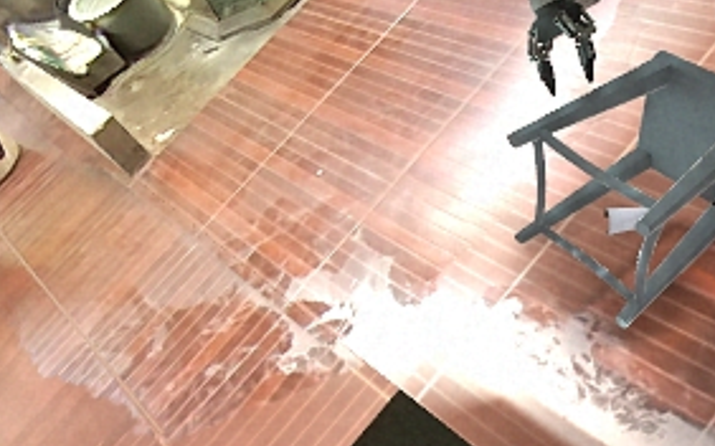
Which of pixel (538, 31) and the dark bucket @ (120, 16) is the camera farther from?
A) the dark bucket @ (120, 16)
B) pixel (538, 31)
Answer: A)
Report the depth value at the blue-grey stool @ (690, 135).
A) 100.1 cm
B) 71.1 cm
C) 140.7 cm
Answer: A)
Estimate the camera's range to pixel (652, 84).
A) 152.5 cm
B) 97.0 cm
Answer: B)
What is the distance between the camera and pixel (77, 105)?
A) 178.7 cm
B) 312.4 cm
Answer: A)
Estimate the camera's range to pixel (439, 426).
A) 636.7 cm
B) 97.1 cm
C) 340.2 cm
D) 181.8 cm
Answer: B)
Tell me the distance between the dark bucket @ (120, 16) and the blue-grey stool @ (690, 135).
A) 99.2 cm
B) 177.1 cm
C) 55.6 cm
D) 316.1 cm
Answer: B)
